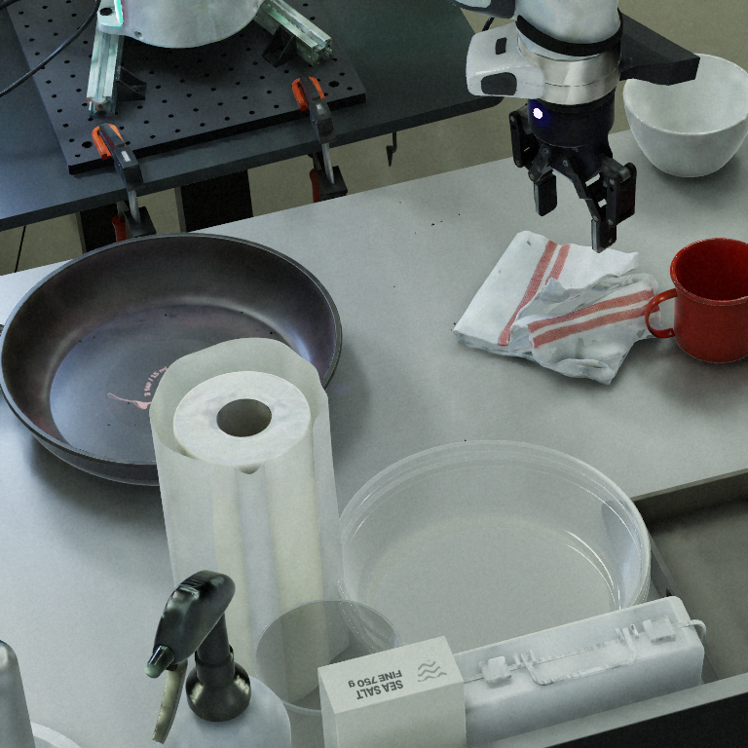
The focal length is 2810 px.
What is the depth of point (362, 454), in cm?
249.8
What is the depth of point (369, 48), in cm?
286.5
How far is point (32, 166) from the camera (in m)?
2.76
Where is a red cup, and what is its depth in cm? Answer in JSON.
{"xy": [717, 260], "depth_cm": 257.8}
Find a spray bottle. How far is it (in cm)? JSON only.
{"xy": [231, 720], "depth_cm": 207.3}
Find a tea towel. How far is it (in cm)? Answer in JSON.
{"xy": [576, 284], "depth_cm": 260.2}
